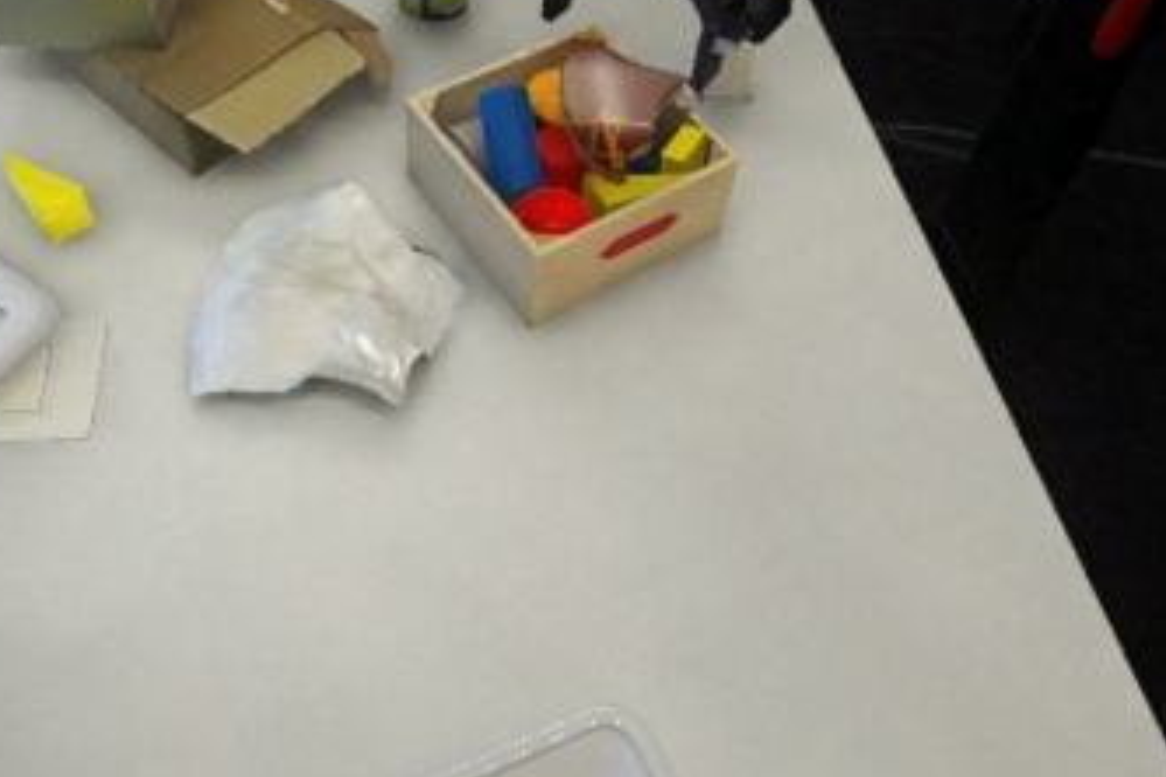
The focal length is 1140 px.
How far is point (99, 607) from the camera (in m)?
0.501
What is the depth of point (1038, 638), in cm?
49.8
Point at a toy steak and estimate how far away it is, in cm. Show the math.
Location: (621, 89)
Edges: (560, 86), (654, 133)
Size in the image = sqrt((654 - 560)^2 + (133 - 86)^2) = 105 px
Real size ≈ 5.7 cm
Distance from the camera = focal length * real size / size in the image = 1140 * 5.7 / 105 = 61.9 cm
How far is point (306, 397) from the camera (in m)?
0.574
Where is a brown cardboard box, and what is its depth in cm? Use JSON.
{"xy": [260, 57], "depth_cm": 66.5}
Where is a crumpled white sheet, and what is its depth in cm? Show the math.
Location: (372, 313)
Edges: (207, 285), (461, 298)
Size in the image = sqrt((461 - 207)^2 + (298 - 285)^2) = 254 px
Real size ≈ 13.8 cm
Distance from the camera = focal length * real size / size in the image = 1140 * 13.8 / 254 = 61.9 cm
